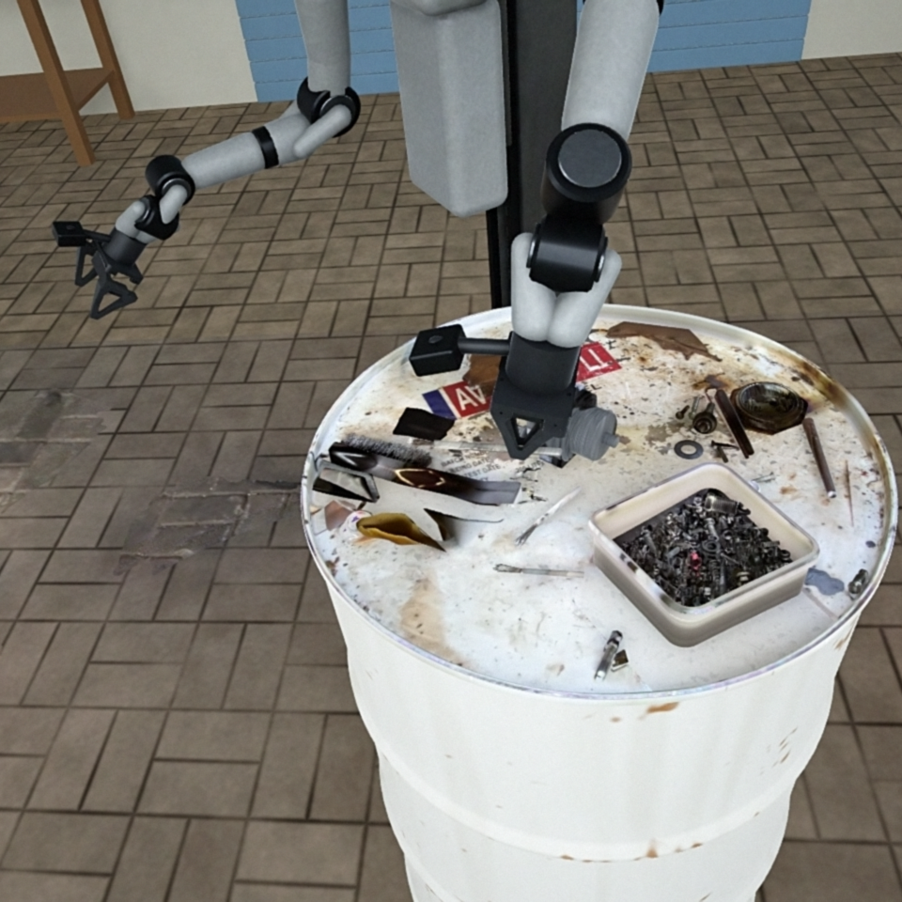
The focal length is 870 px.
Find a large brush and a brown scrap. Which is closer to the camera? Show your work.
Large brush: pixel (386, 465), depth ≈ 91.2 cm
Brown scrap: pixel (660, 334), depth ≈ 106.2 cm
Comparison: 91.2 < 106.2
Closer to the camera: large brush
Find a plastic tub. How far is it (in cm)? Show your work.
Position in the image: (710, 623)
Edges: (619, 590), (782, 511)
Apparent size = √((782 - 619)² + (590 - 511)²) = 181 px
Real size ≈ 15.7 cm
Distance = focal length × real size / apparent size = 870 × 15.7 / 181 = 75.5 cm
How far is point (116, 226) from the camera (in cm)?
138.0
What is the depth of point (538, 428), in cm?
78.9
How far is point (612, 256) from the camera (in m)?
0.677
